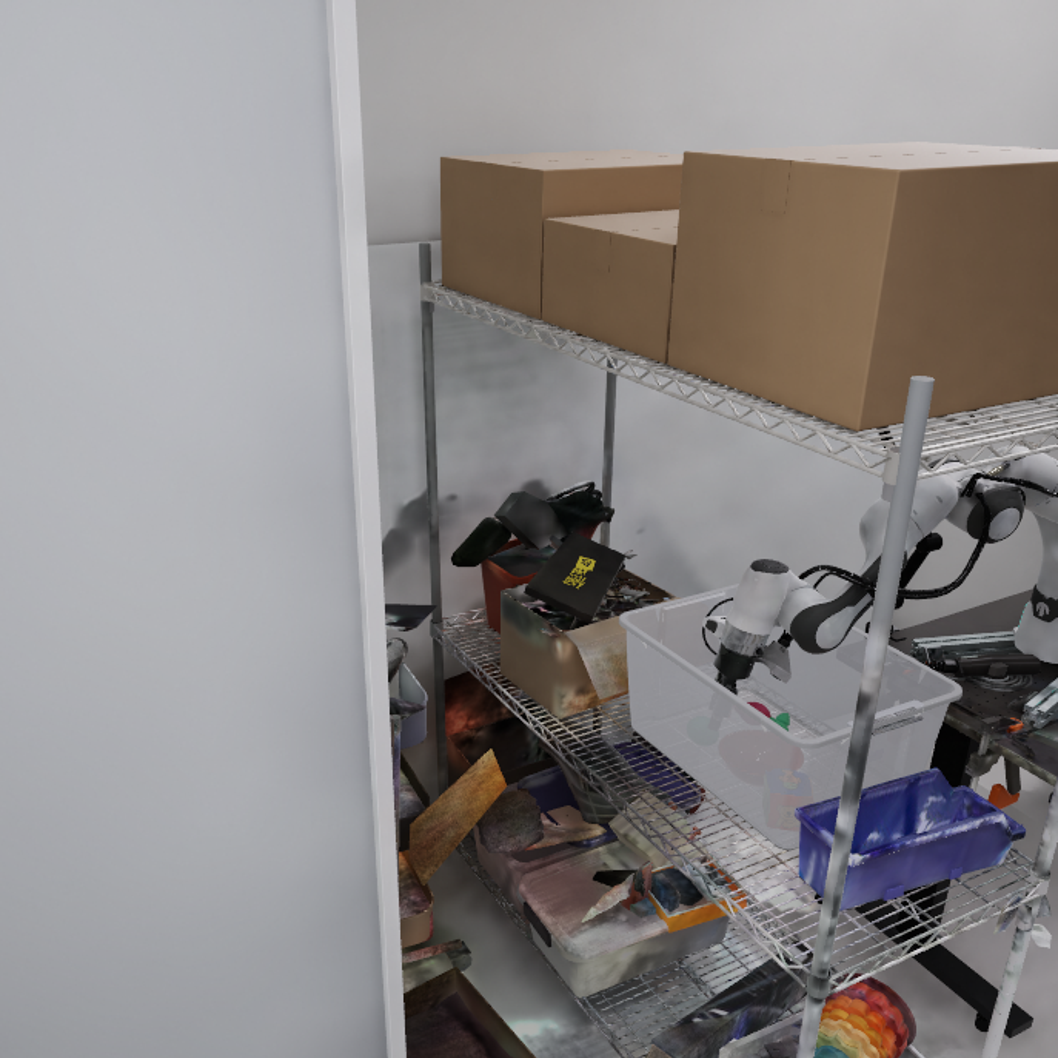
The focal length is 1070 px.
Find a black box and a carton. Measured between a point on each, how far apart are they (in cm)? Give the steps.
Black box: pixel (590, 572), depth ≈ 232.3 cm
Carton: pixel (518, 199), depth ≈ 197.4 cm
Difference across the image ≈ 70.1 cm
Depth difference = 232.3 - 197.4 = 34.9 cm
Total distance = sqrt(difference across the image^2 + depth difference^2) = sqrt(70.1^2 + 34.9^2) = 78.3 cm
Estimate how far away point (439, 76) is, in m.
2.27
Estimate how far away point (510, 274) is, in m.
2.05
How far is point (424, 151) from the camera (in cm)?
231.4
